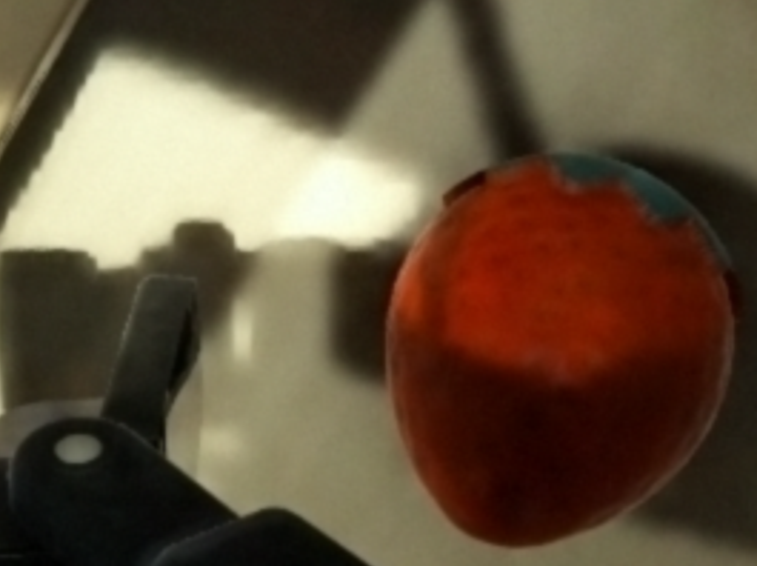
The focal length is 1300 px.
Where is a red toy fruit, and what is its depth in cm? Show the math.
Pixel: (504, 424)
Opposite edges: (503, 163), (620, 514)
Size in pixels = √((620 − 503)² + (514 − 163)²) = 370 px
True size ≈ 4.4 cm
Distance from the camera = focal length × true size ÷ size in pixels = 1300 × 4.4 ÷ 370 = 15.5 cm
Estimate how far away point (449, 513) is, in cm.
15.6
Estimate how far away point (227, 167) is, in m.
0.18
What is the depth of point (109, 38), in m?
0.18
